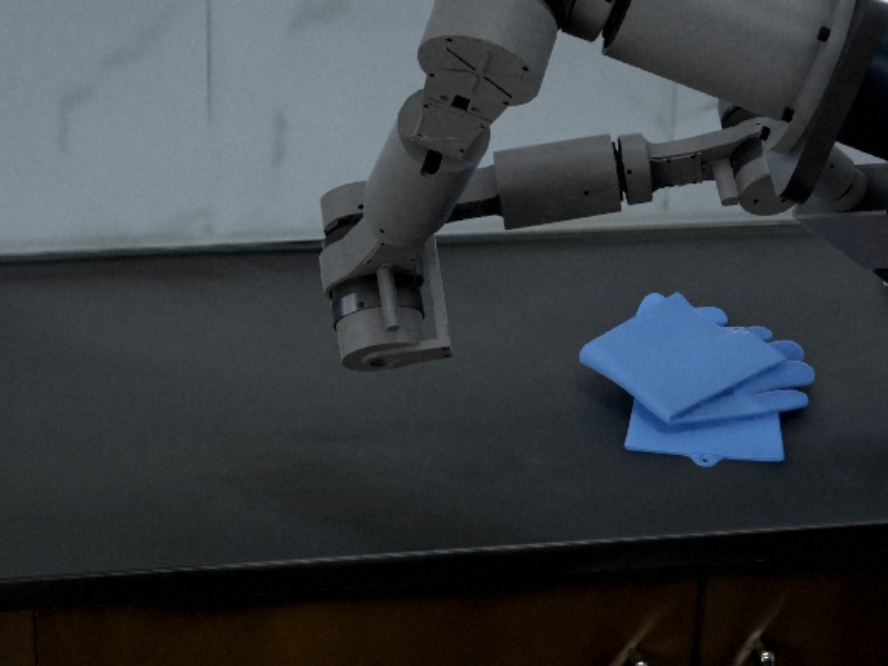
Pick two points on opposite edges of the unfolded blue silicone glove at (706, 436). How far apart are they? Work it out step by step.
Real span ≈ 12.8 cm
Edges: (627, 429), (783, 444)
Span in the image = √((783 − 627)² + (444 − 429)²) = 157 px
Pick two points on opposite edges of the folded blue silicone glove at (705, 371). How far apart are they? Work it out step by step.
Real span ≈ 17.5 cm
Edges: (607, 331), (795, 408)
Span in the image = √((795 − 607)² + (408 − 331)²) = 203 px
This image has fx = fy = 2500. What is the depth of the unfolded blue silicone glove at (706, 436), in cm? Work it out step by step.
Depth = focal length × real span / span in the image = 2500 × 12.8 / 157 = 203.8 cm
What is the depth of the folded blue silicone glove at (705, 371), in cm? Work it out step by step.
Depth = focal length × real span / span in the image = 2500 × 17.5 / 203 = 215.5 cm
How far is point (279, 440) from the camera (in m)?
2.040
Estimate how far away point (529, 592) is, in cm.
193.1
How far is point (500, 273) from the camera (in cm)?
236.2
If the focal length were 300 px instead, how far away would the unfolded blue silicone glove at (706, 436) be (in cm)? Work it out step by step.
Depth = focal length × real span / span in the image = 300 × 12.8 / 157 = 24.5 cm
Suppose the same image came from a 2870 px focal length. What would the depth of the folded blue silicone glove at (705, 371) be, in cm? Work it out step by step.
Depth = focal length × real span / span in the image = 2870 × 17.5 / 203 = 247.4 cm
